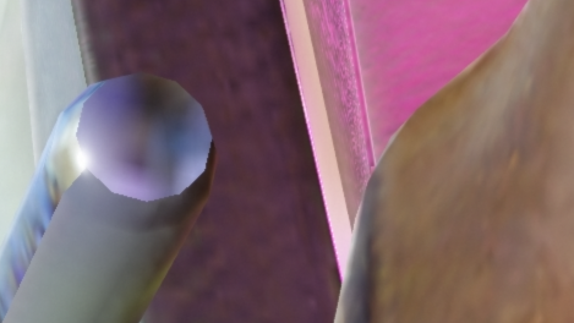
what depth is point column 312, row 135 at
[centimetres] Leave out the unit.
66.9
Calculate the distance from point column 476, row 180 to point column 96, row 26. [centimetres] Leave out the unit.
19.8
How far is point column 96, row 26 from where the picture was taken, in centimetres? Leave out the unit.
68.7
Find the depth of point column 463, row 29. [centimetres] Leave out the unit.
61.2
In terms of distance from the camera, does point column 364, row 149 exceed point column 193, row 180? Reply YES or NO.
YES
